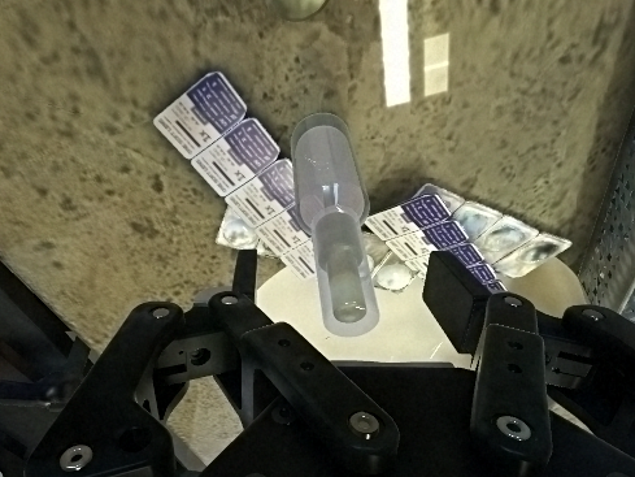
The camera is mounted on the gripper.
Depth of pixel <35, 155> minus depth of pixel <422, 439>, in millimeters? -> 156
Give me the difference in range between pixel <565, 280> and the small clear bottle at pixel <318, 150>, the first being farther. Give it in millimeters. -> 227
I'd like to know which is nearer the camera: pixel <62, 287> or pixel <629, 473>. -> pixel <629, 473>
